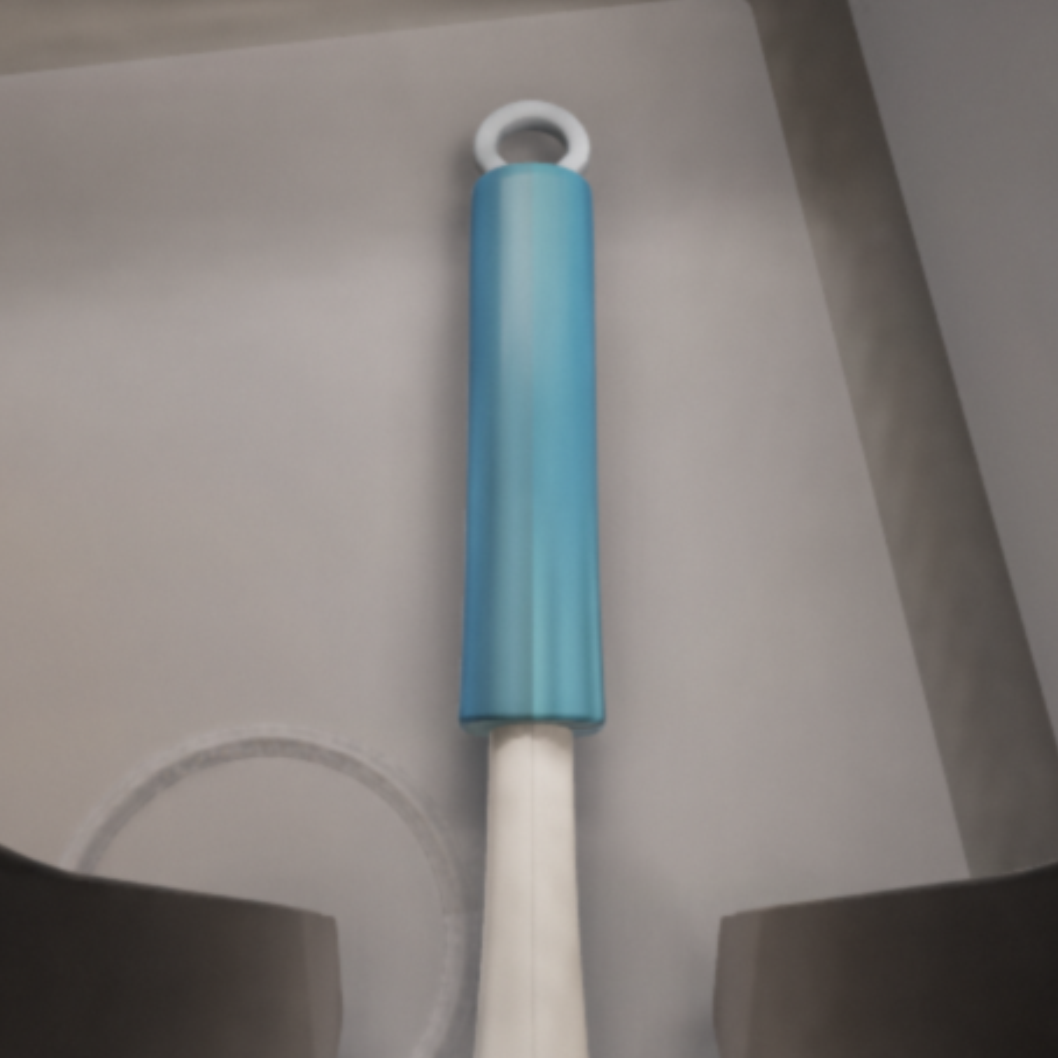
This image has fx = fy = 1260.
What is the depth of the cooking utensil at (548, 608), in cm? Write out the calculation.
True span ≈ 1.3 cm
Endpoints: (461, 608), (600, 608)
Span in pixels = 600 - 461 = 139 px
Depth = focal length × true span / span in pixels = 1260 × 1.3 / 139 = 11.8 cm
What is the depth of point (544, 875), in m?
0.109
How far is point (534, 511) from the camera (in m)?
0.119
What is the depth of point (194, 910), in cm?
6.5
